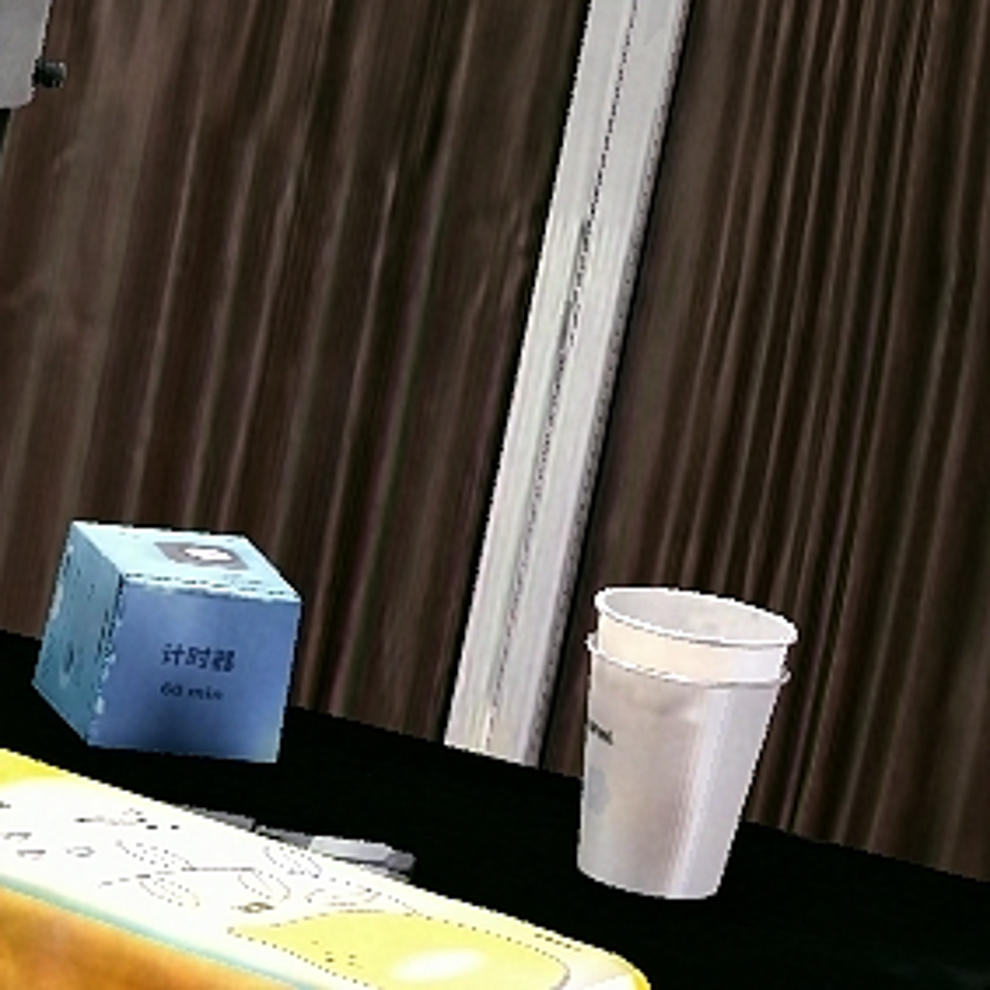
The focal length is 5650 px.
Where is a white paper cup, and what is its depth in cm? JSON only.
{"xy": [648, 799], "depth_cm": 206.7}
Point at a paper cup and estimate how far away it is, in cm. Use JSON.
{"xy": [729, 652], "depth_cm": 205.1}
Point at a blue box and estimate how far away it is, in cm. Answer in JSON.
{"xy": [190, 634], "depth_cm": 215.9}
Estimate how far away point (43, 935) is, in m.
1.678
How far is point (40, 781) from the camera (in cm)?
180.1
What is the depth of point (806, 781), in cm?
255.5
